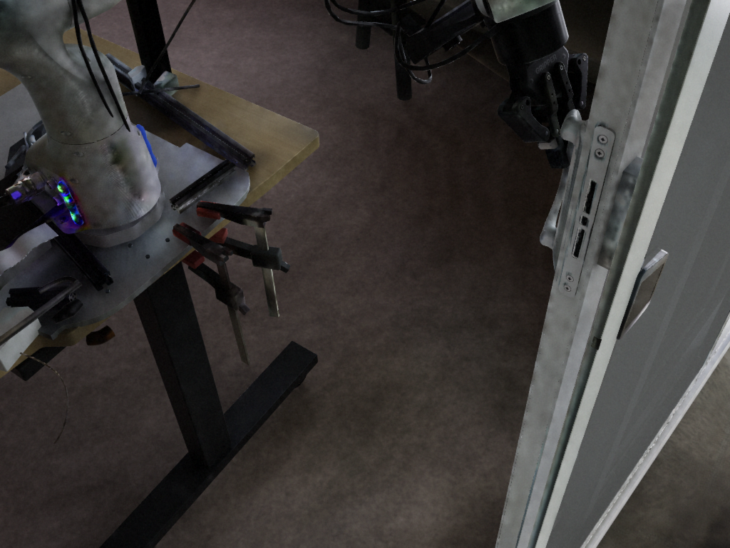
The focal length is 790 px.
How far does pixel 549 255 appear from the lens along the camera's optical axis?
2153 millimetres

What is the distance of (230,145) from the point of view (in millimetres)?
1310

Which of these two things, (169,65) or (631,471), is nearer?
(169,65)

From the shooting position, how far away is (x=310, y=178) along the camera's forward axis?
2.393 m

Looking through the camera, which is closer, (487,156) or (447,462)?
(447,462)

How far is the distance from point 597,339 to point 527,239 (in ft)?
5.076

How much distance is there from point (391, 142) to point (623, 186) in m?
1.794

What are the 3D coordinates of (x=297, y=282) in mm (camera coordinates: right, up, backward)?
(-180, -22, -2114)

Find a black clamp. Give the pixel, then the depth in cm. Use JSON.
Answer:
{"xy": [261, 257], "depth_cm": 124.1}

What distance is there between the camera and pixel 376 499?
5.543 feet

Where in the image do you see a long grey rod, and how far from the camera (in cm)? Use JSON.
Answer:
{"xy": [73, 287], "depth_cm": 108.0}

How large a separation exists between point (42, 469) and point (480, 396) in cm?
100.2

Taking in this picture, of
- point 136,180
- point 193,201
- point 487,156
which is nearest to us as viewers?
point 136,180

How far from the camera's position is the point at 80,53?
1006mm

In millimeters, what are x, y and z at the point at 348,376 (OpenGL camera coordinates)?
(-39, -246, -1905)

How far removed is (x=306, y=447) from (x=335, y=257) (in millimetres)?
588

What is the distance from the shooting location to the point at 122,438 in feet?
5.933

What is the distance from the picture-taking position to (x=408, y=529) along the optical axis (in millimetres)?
1644

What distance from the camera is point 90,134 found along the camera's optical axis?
1041 millimetres
